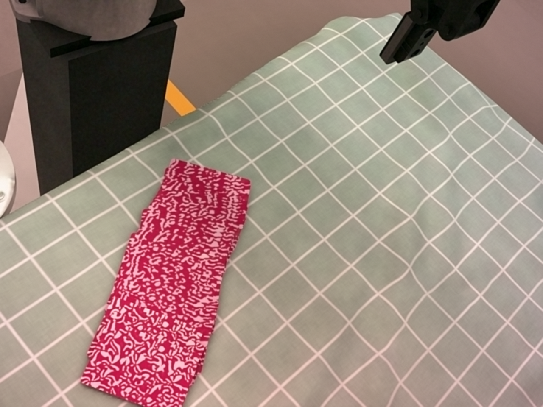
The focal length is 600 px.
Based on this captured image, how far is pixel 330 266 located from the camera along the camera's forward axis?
2.003 feet

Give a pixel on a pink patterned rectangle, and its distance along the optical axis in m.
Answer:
(169, 335), 0.525 m

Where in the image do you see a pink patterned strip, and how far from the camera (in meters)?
(225, 222), 0.596 meters

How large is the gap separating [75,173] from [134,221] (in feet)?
1.053

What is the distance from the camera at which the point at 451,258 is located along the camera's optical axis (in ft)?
2.144

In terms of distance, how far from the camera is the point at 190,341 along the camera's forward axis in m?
0.527

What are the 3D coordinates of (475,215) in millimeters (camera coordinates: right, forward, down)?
(237, 692, 14)

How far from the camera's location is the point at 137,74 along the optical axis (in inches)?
29.47

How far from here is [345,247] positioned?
2.056ft

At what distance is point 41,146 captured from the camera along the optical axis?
93.8 centimetres

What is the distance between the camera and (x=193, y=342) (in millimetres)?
528

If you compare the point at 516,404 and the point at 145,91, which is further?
the point at 145,91

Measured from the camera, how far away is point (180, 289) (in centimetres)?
54.9

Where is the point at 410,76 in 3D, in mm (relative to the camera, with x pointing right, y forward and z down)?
(181, 778, -166)

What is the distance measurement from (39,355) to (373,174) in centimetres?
39.5

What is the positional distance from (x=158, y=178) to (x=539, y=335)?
17.14 inches

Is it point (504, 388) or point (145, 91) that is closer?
point (504, 388)

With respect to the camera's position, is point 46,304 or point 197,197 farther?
point 197,197

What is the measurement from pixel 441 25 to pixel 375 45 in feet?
1.643
